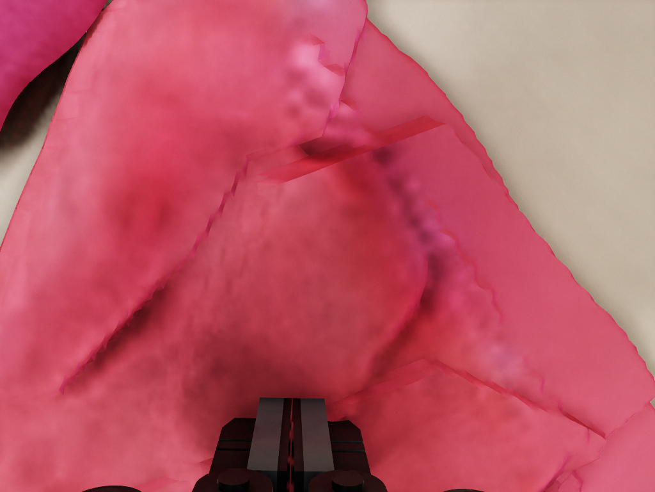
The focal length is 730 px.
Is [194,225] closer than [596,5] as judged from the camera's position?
Yes

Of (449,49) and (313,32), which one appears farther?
(449,49)

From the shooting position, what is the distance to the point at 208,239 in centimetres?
15.0

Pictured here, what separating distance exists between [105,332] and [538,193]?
0.104m

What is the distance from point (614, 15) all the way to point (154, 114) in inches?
4.23

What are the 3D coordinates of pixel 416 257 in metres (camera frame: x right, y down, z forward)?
(0.018, 0.002, 0.152)

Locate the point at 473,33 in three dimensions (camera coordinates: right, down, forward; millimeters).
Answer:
(34, -49, 169)

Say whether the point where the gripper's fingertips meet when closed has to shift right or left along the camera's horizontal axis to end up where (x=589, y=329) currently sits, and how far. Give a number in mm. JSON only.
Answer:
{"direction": "right", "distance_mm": 68}

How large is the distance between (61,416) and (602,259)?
131 millimetres

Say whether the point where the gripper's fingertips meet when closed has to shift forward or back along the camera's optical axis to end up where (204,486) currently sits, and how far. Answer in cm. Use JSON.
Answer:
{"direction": "back", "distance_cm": 3.9}

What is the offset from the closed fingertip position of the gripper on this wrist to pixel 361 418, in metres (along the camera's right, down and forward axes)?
(0.015, -0.007, 0.000)

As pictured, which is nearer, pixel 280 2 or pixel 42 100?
pixel 280 2

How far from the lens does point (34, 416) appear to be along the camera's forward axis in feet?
0.517

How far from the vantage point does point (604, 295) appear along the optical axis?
0.593 ft

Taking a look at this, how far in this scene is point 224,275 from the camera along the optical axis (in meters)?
0.149

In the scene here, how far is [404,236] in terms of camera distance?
0.151 meters

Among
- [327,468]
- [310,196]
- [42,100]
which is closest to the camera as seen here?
[327,468]

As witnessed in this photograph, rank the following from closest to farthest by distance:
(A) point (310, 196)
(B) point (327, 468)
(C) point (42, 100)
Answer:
(B) point (327, 468) → (A) point (310, 196) → (C) point (42, 100)

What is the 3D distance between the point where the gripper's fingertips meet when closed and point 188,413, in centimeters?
2.3

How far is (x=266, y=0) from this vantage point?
0.147 meters

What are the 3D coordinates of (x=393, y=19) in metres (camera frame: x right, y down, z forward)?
(0.015, -0.052, 0.168)

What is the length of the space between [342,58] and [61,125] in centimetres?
6.1

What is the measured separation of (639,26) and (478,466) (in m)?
0.107

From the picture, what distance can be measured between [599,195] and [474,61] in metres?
0.044

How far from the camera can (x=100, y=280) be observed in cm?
15.2

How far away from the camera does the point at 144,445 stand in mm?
157

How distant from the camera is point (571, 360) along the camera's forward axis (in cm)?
16.7
